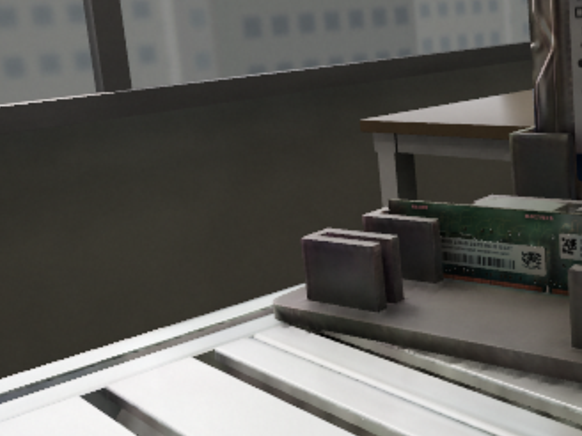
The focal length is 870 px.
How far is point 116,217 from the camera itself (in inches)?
87.92

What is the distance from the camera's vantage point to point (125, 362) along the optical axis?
32.8cm

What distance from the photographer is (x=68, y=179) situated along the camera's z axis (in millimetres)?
2155

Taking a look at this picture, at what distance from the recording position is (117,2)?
211.0 cm

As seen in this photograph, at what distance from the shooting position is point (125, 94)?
2.10 meters

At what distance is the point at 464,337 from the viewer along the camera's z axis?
27.7 cm

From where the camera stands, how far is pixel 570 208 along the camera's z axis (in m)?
0.38

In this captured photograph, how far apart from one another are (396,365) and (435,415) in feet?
0.13

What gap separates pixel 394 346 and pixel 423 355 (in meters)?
0.01

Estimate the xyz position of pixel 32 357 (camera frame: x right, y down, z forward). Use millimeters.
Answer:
(-595, 323, 2161)

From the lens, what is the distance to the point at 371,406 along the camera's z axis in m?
0.26

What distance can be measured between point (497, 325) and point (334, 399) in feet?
0.20

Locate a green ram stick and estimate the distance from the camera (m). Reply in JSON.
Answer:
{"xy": [513, 250], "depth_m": 0.315}

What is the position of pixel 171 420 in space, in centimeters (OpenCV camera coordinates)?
(-3.4, 5.9, 26.5)
